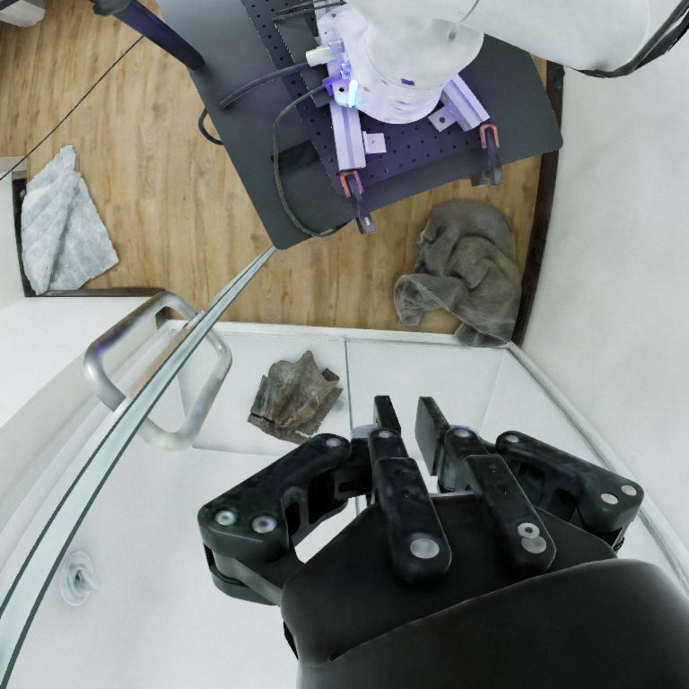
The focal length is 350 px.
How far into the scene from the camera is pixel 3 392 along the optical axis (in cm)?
59.4

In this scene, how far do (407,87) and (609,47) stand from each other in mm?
234

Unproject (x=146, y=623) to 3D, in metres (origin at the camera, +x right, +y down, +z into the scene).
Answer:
(-0.705, 0.992, 0.846)

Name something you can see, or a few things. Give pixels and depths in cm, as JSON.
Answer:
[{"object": "crumpled bath mat", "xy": [467, 282], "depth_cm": 133.4}, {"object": "loose cord", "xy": [269, 77], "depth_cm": 41.5}, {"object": "clamp", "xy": [495, 176], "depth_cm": 50.4}, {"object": "shower door", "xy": [99, 452], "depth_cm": 14.8}]

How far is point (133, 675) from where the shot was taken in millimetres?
643

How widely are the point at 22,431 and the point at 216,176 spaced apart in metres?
1.074

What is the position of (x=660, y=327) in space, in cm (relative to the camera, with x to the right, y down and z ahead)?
(80.7, -4.5, 65.1)

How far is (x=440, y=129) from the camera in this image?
496mm

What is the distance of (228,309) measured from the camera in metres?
1.416

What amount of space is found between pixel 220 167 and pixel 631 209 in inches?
54.79

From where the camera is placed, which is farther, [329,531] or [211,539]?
[329,531]

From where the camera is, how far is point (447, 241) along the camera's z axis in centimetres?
125.6

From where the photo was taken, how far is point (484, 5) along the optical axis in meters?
0.124

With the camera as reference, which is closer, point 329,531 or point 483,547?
point 483,547

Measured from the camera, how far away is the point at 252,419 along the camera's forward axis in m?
1.579

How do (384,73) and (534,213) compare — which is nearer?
(384,73)

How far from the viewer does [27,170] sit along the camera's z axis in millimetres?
1061

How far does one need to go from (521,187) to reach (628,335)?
76.1 cm
